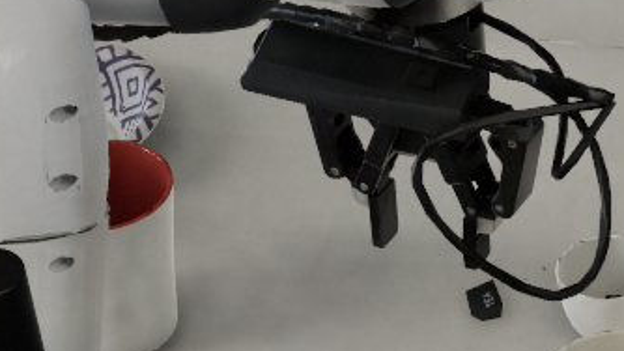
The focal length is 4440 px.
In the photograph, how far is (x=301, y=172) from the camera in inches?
110.37

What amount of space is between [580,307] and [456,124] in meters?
0.29

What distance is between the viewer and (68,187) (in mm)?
1869

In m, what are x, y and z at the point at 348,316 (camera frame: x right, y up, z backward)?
(0.022, -0.085, -2.686)

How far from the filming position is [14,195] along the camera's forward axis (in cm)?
185.4

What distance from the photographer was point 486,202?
249.3 centimetres

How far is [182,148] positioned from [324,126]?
0.33m

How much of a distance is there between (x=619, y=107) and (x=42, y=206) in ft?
3.34

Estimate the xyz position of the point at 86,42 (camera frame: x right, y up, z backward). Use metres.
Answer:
(-0.095, 0.056, -1.874)

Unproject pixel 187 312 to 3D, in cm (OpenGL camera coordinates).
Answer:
(-7.5, -8.3, -270.2)

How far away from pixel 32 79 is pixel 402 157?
0.97 m

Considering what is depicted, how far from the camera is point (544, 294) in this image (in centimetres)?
234.3

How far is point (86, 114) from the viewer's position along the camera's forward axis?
6.141 ft

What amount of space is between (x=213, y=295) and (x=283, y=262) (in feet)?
0.17

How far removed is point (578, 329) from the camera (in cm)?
262.7

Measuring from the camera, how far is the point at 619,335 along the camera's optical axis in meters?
2.47

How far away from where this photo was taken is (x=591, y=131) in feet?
7.62
